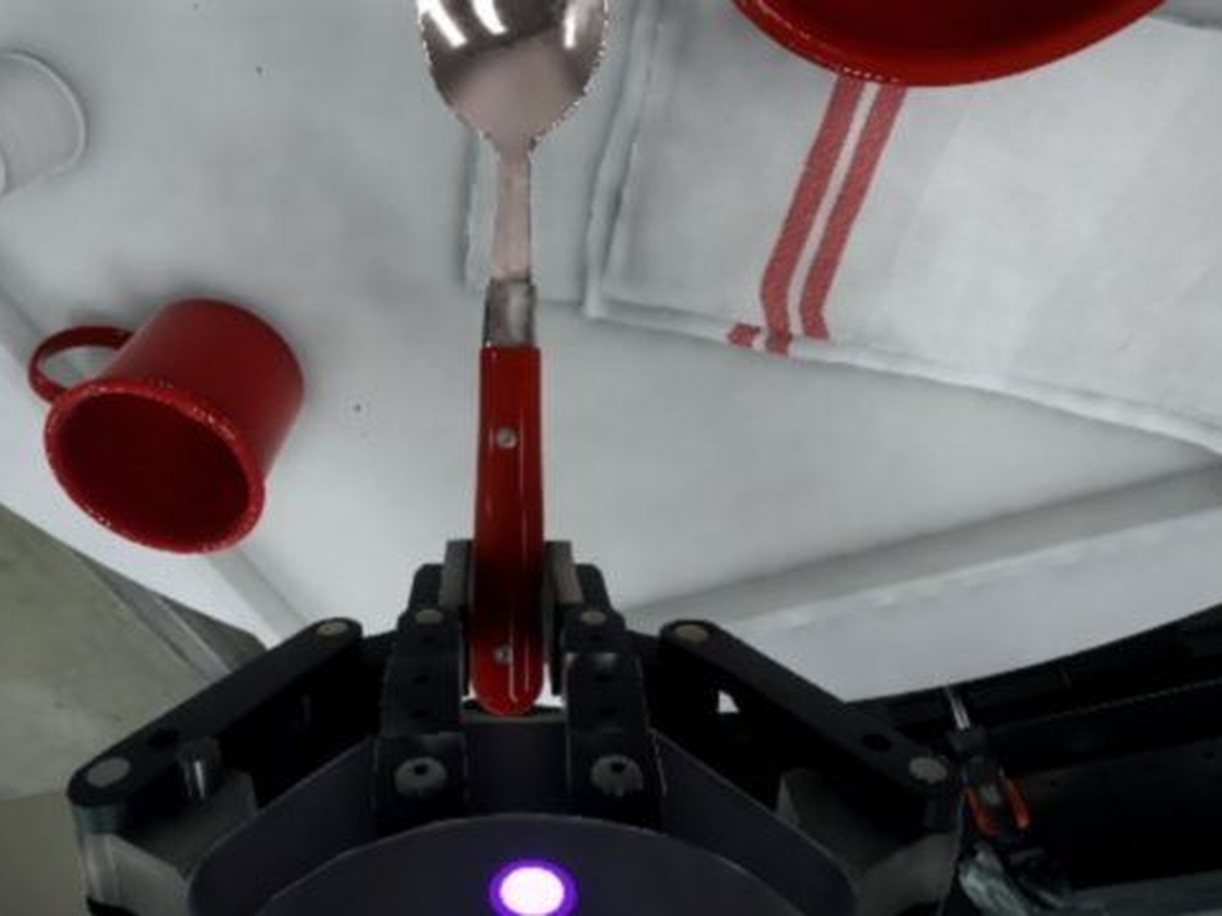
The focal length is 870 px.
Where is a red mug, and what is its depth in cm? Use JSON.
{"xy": [220, 429], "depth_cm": 33.4}
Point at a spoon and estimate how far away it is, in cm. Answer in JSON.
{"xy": [557, 54], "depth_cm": 19.2}
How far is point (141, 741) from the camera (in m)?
0.131
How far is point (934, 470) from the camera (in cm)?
39.8
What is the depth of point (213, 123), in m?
0.343
